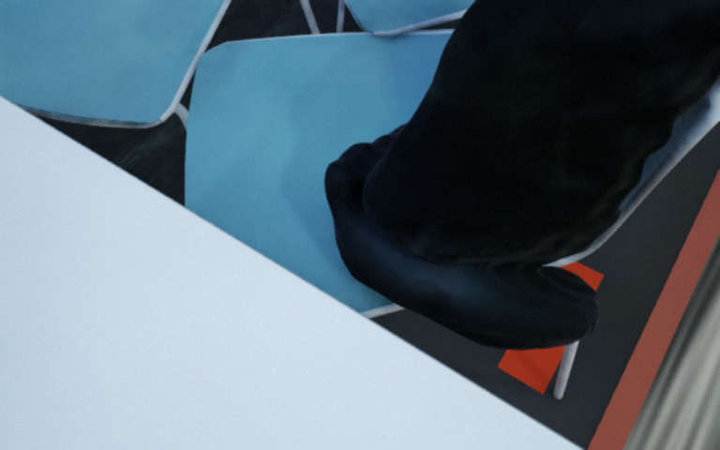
(1) the depth at the spot at 595,348, in cm?
Solution: 101.5
(2) Depth estimate for the black backpack at 533,100, please. I need it in cm.
Solution: 32.5
(3) Need to know the nearer one: the spot at 3,199 or the spot at 248,135.
Solution: spot at 3,199
(4) Distance of the spot at 487,185 from the lens, in cm?
Solution: 38.7
(5) How far do you reckon the spot at 248,135 is from the black backpack at 533,100, in cm?
Solution: 48.1
(6) Check whether the distance from the camera to the spot at 667,39 is below 20cm. Write 1 for yes and 0 for no.
Solution: 0
(7) Looking at this photo, would you say the spot at 137,168 is nearer to the camera than the spot at 121,189? Write 1 for yes and 0 for no.
Solution: 0
